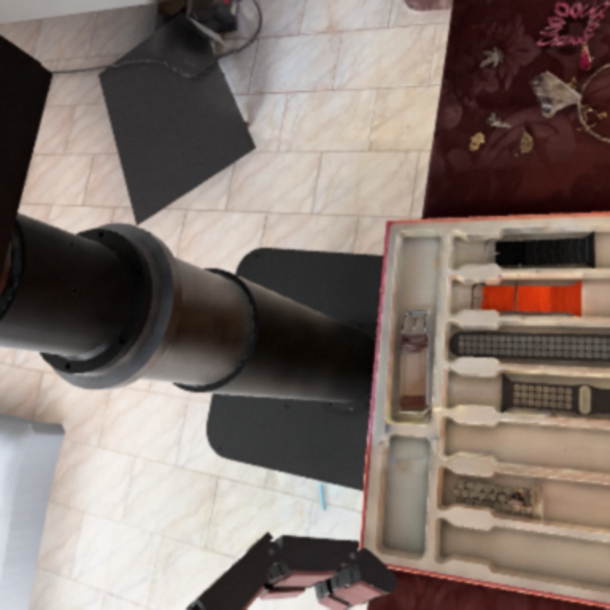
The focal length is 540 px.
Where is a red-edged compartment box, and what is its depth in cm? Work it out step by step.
Position in the image: (580, 467)
Edge pixels: (504, 216), (504, 589)
Size in the image = 589 - 216 = 373 px
Real size ≈ 32.3 cm
Depth = focal length × real size / size in the image = 540 × 32.3 / 373 = 46.8 cm
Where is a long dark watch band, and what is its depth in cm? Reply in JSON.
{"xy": [553, 351], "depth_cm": 48.2}
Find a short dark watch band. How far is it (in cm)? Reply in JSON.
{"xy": [537, 397], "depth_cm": 47.9}
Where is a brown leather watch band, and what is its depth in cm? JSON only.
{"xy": [409, 358], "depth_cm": 52.2}
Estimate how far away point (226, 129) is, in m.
2.012
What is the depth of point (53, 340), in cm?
47.2
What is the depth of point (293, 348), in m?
0.796
